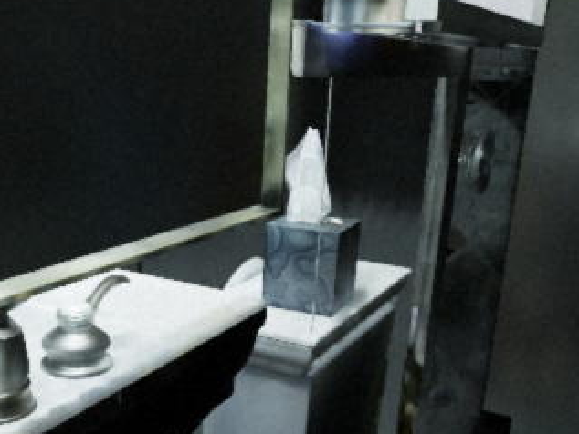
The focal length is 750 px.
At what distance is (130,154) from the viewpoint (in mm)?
575

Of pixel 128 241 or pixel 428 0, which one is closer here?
pixel 128 241

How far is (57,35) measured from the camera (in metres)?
0.489

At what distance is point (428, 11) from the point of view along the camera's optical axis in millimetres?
794

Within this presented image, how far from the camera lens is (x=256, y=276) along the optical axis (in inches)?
51.99

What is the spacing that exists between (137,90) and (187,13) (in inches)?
3.51

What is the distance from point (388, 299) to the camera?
133.0 cm

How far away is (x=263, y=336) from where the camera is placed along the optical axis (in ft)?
3.426

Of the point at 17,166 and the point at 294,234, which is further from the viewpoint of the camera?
the point at 294,234

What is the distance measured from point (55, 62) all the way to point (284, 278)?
2.239 ft

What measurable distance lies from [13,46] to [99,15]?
0.282 feet

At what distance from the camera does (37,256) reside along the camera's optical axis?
1.620 feet

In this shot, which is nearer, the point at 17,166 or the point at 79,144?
the point at 17,166

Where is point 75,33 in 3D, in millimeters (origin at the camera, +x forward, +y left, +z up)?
(505, 145, 124)

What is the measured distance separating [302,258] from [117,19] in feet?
2.040

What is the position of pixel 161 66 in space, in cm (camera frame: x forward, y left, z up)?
(59.9, 10.2, 11.9)

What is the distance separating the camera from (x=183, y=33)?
0.621m
